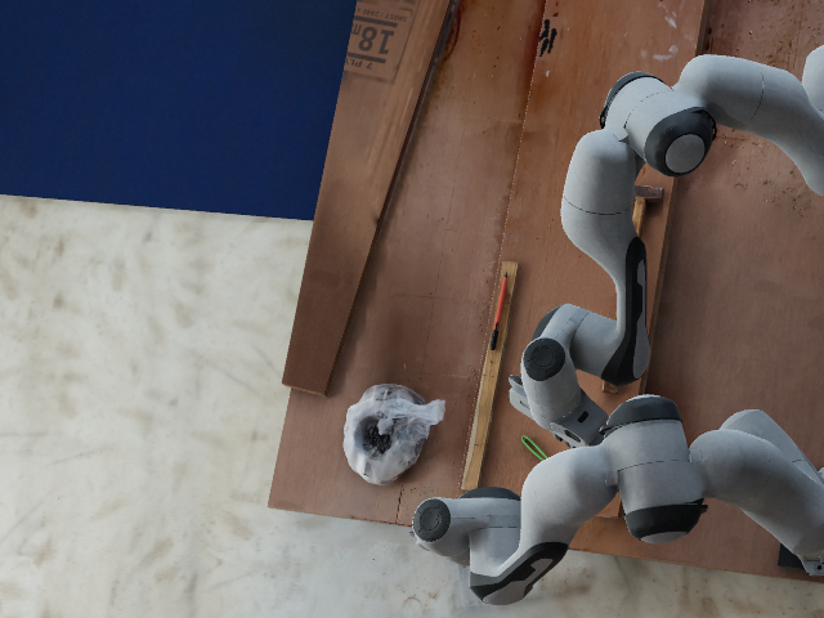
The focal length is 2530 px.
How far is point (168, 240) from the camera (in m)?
4.99
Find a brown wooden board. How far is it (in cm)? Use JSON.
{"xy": [392, 45], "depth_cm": 479.4}
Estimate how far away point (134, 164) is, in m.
5.05
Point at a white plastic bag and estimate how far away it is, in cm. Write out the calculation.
Position in the image: (385, 440)
Endpoints: (357, 473), (412, 390)
Apparent size = sqrt((412 - 357)**2 + (473 - 390)**2) = 100 px
Physical size ~ 18.1 cm
Depth = focal length * physical size / apparent size = 2530 * 18.1 / 100 = 457.9 cm
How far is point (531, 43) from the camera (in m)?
4.71
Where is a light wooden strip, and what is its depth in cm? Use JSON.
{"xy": [484, 428], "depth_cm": 448.5}
